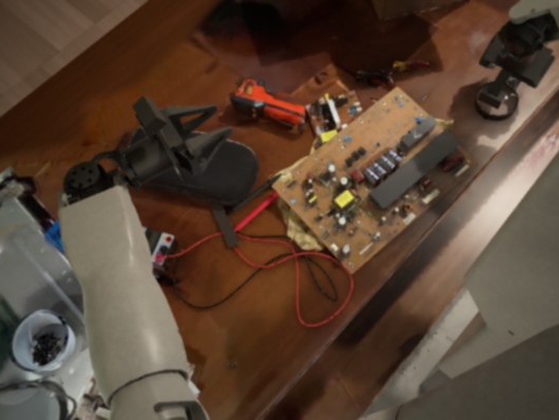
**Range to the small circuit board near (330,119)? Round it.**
That's 110 cm.

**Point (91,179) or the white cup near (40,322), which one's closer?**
Should be point (91,179).

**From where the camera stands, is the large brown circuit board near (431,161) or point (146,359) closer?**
Should be point (146,359).

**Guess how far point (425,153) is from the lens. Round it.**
About 102 cm.

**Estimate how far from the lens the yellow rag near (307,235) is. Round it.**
Maybe 100 cm.

